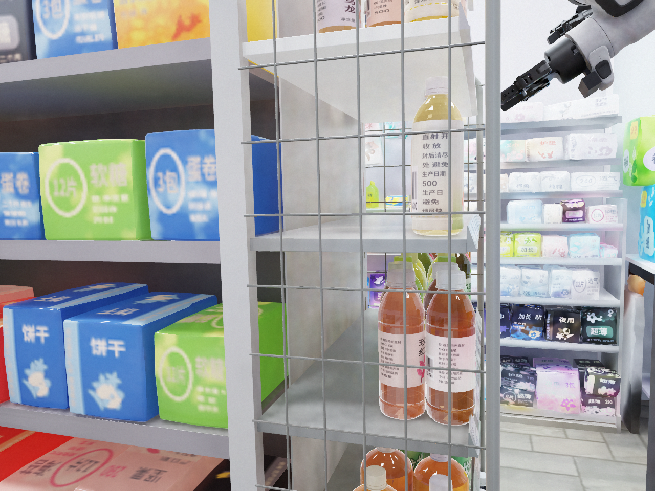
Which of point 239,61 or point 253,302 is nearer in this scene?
point 239,61

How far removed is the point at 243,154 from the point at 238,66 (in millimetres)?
110

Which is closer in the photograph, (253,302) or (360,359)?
(253,302)

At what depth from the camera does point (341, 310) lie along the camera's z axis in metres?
1.111

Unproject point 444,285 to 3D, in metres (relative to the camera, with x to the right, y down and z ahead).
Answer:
(0.151, 0.051, 0.655)

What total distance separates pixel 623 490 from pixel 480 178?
1346 millimetres

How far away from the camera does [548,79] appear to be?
1000 millimetres

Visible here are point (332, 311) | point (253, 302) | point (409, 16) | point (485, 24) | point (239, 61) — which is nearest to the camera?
point (485, 24)

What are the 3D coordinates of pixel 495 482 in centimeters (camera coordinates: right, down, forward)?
(19.4, 27.4, 58.7)

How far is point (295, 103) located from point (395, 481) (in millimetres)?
617

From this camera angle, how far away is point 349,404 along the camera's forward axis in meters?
0.738

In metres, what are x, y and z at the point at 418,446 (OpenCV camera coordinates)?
(0.114, 0.251, 0.632)

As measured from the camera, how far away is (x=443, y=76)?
619 millimetres

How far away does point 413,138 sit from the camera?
2.082ft

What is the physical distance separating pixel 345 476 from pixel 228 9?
881mm

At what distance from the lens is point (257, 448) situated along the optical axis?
2.286 feet

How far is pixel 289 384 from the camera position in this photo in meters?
0.819

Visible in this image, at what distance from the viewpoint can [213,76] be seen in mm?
652

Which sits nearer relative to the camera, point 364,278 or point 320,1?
point 320,1

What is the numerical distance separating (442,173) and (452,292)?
5.68 inches

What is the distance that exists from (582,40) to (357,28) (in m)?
0.570

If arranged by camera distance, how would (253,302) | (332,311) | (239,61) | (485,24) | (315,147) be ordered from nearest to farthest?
(485,24) → (239,61) → (253,302) → (315,147) → (332,311)

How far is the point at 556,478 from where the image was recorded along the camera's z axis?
6.157 ft
